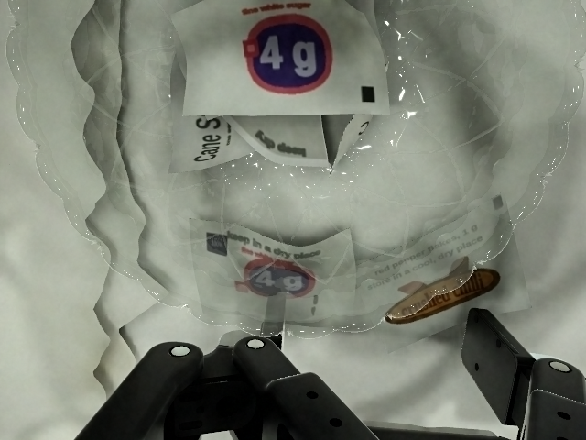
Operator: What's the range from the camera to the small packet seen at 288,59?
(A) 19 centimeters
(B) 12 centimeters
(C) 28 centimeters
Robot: (B) 12 centimeters
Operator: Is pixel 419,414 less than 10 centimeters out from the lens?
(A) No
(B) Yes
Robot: (A) No
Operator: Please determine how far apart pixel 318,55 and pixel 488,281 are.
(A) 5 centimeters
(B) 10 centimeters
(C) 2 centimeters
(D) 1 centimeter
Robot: (B) 10 centimeters
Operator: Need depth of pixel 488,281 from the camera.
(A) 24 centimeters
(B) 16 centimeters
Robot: (B) 16 centimeters
